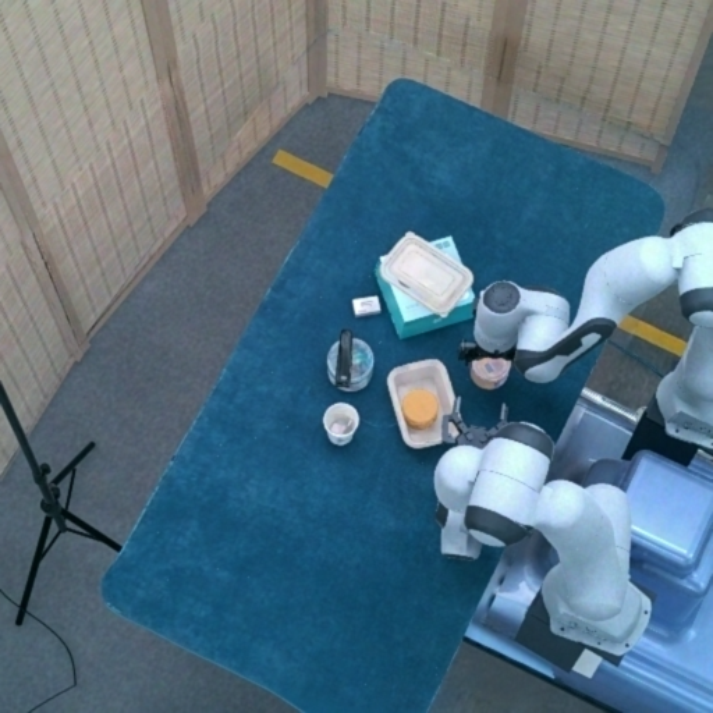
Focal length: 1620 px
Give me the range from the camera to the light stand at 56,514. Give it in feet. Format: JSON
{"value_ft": 12.3}
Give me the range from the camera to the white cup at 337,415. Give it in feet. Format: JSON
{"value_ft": 11.2}
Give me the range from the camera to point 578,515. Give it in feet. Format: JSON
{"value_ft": 9.0}
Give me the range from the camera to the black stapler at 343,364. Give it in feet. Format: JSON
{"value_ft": 11.1}
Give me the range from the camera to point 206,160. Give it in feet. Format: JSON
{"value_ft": 14.0}
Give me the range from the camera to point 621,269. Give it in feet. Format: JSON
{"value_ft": 9.4}
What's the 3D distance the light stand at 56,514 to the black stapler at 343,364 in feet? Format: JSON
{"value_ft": 2.8}
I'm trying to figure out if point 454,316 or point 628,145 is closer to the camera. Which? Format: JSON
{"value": "point 454,316"}
